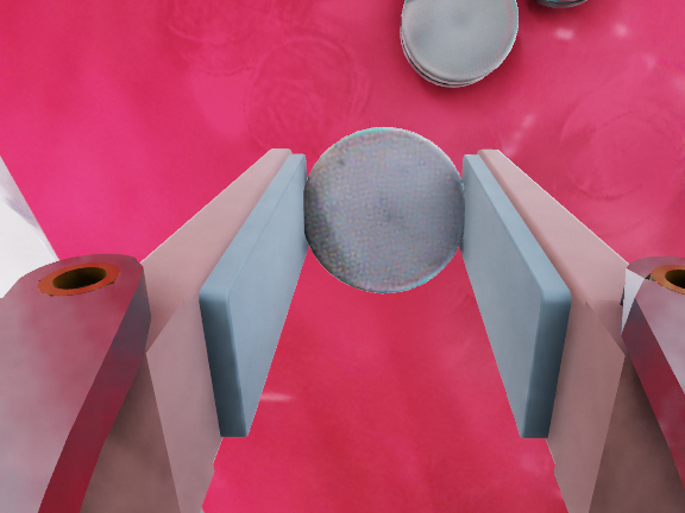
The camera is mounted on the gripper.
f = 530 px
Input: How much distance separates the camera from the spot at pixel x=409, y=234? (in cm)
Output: Roughly 10.5 cm
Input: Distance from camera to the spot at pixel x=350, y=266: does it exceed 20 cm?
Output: No
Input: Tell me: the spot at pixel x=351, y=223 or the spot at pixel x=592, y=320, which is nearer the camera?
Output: The spot at pixel x=592, y=320
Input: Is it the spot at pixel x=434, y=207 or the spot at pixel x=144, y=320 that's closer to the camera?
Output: The spot at pixel x=144, y=320
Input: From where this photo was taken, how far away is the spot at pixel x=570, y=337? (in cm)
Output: Roughly 5.2 cm
